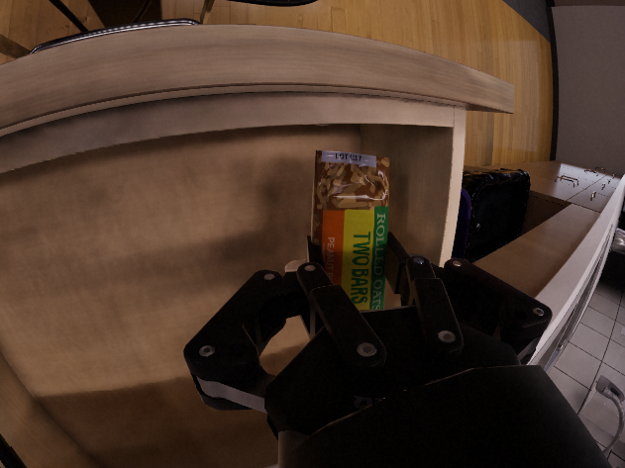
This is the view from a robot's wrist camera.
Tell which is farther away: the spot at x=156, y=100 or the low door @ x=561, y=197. the low door @ x=561, y=197
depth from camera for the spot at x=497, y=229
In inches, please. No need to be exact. about 38 in
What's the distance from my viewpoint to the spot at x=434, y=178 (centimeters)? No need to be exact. about 16 cm
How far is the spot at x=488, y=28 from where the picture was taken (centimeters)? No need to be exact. about 118 cm
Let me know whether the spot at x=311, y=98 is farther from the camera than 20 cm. no
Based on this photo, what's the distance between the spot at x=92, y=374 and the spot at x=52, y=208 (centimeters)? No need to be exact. about 15 cm
